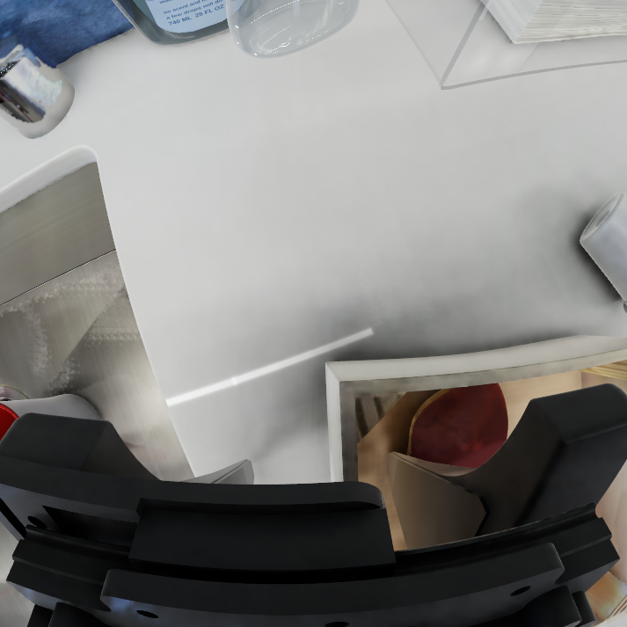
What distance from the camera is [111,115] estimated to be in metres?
0.176

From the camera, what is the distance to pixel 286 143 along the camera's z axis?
0.579ft

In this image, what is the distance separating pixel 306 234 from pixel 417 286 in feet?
0.180

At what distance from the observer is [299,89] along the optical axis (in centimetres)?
17.8

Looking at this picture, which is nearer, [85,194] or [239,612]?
[239,612]

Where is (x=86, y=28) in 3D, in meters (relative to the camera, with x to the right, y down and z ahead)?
(-0.131, -0.159, 0.159)

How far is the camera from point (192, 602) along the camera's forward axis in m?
0.031

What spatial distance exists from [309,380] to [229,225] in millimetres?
78

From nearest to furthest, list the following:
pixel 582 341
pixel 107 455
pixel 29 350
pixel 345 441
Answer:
pixel 107 455 < pixel 345 441 < pixel 582 341 < pixel 29 350

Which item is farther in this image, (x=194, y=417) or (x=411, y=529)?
(x=194, y=417)

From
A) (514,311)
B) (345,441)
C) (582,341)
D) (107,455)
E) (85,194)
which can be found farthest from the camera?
(85,194)

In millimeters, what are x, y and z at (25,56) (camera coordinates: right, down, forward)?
(-142, -121, 128)

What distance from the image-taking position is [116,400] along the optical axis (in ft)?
1.103

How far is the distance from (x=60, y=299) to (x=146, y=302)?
0.237 metres

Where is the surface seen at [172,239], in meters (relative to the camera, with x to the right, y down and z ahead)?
(-0.065, -0.033, 0.173)

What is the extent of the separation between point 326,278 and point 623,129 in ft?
0.718

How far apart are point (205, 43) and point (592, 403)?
0.761 feet

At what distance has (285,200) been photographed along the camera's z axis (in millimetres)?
175

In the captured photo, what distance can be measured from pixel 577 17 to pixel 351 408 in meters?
0.257

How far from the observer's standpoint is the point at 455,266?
0.175 m

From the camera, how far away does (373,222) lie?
0.575 feet

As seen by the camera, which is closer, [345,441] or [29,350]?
[345,441]

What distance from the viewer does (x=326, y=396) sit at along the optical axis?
0.170 meters
